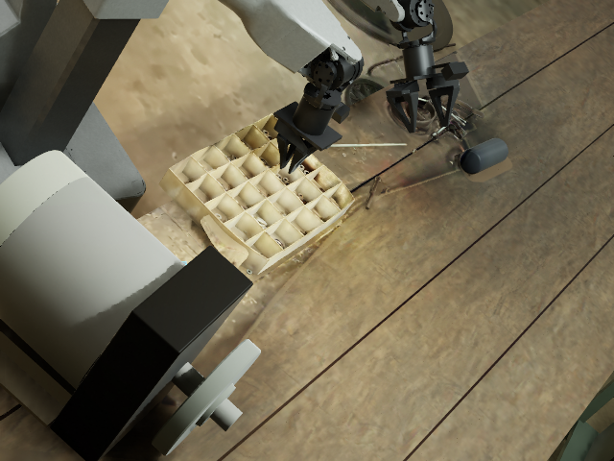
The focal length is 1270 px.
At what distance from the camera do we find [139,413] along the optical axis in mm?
1582

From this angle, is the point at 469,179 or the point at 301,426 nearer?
the point at 301,426

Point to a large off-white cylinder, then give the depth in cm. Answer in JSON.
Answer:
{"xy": [84, 291], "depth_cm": 152.6}

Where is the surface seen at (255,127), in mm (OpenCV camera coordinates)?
(-89, -179, 2195)

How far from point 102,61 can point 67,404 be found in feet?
3.945

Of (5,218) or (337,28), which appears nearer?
(5,218)

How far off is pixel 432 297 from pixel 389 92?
0.405 metres

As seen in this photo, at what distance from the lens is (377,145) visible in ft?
7.975

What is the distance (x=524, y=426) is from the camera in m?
2.101

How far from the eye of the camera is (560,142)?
285.2 cm

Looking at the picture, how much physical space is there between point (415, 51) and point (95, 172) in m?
0.876

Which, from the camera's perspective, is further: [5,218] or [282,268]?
[282,268]

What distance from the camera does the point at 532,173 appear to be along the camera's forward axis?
269.0 cm

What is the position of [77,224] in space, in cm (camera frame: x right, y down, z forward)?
(-28.1, -0.8, 154.9)

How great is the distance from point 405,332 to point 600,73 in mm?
1386

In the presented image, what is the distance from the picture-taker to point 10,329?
63.85 inches

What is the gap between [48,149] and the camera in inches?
108.81

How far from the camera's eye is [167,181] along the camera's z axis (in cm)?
200.5

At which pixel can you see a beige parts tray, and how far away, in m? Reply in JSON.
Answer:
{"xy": [194, 172], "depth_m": 2.054}
